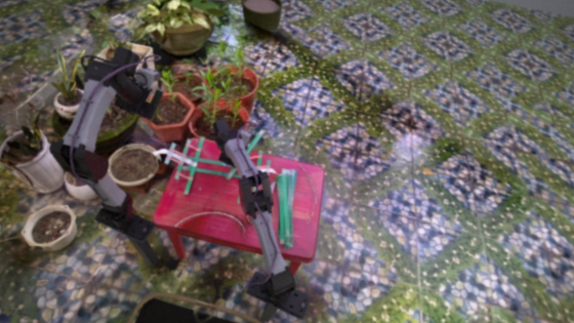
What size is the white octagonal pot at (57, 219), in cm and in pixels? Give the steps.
Physical size: about 21.6 cm
Edges: (49, 205), (49, 249)
Apparent size = 249 - 205 = 44 px
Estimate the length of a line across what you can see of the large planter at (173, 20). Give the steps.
Physical size: about 45.8 cm
Edges: (147, 4), (206, 40)
Apparent size = sqrt((206 - 147)^2 + (40 - 4)^2) = 69 px
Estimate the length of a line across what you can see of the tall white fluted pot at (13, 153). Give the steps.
Physical size: about 34.6 cm
Edges: (18, 131), (41, 192)
Apparent size = sqrt((41 - 18)^2 + (192 - 131)^2) = 65 px
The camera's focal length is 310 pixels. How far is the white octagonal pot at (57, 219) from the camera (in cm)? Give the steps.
Depth = focal length * physical size / apparent size = 310 * 21.6 / 44 = 152.2 cm
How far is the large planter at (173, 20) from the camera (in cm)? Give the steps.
Depth = focal length * physical size / apparent size = 310 * 45.8 / 69 = 205.8 cm
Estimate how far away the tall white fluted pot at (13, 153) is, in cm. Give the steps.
Depth = focal length * physical size / apparent size = 310 * 34.6 / 65 = 165.0 cm
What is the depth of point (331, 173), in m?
2.015
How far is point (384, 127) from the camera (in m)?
2.309
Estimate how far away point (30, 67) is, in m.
2.251
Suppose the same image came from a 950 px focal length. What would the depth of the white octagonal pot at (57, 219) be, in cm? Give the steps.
Depth = focal length * physical size / apparent size = 950 * 21.6 / 44 = 466.4 cm
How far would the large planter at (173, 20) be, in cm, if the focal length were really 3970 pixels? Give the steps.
Depth = focal length * physical size / apparent size = 3970 * 45.8 / 69 = 2635.2 cm
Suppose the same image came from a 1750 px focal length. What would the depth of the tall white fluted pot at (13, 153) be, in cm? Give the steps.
Depth = focal length * physical size / apparent size = 1750 * 34.6 / 65 = 931.5 cm
